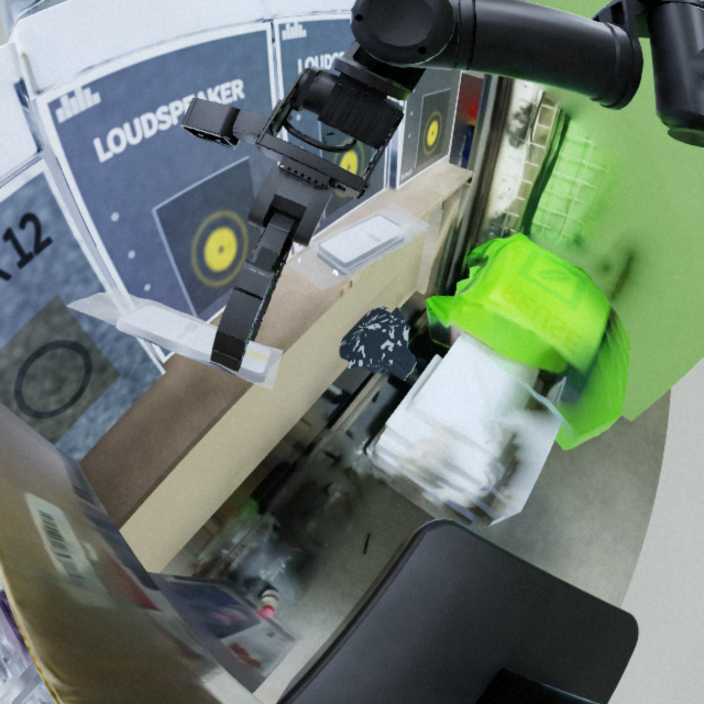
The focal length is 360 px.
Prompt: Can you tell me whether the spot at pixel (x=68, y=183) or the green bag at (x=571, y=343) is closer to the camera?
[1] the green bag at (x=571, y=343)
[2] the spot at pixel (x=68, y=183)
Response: [2]

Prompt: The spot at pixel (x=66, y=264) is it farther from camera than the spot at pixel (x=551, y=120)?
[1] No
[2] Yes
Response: [1]

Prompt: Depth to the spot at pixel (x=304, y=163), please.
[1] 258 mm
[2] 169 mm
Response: [1]

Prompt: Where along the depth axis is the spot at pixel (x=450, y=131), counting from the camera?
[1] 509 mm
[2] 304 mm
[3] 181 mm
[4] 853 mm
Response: [4]

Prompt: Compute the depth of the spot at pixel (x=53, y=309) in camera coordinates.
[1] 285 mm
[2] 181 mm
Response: [1]

